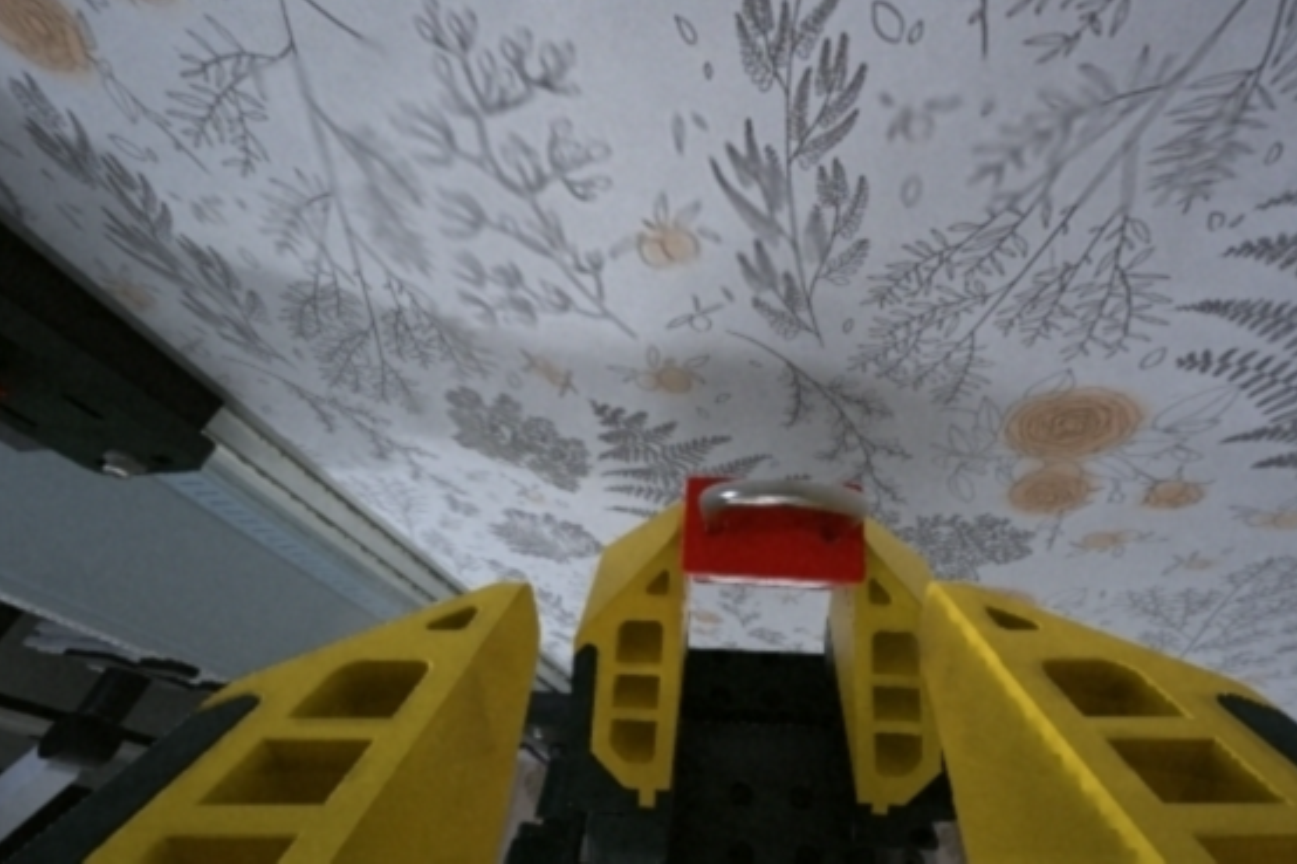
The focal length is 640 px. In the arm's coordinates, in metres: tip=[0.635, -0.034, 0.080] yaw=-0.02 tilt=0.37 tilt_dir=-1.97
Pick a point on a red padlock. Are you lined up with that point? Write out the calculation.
Red padlock: at (733, 551)
Where the gripper would land: (777, 222)
Error right in the image: about 0.000 m
Error up in the image: about -0.027 m
Image right, in the arm's axes = (cos(yaw), sin(yaw)) = (cos(-0.02), sin(-0.02)) = (1.000, -0.020)
Image up, in the arm's axes = (-sin(yaw), cos(yaw)) = (0.020, 1.000)
Move = error right * image right + error up * image up = 0.000 * (1.000, -0.020) + (-0.027) * (0.020, 1.000) = (-0.001, -0.027) m
New position = tip + move = (0.635, -0.034) + (-0.001, -0.027) = (0.634, -0.061) m
Distance to move = sqrt((-0.001)^2 + (-0.027)^2) = 0.027 m
Lined up (within 0.02 m)? 0.027 >= 0.02, so no
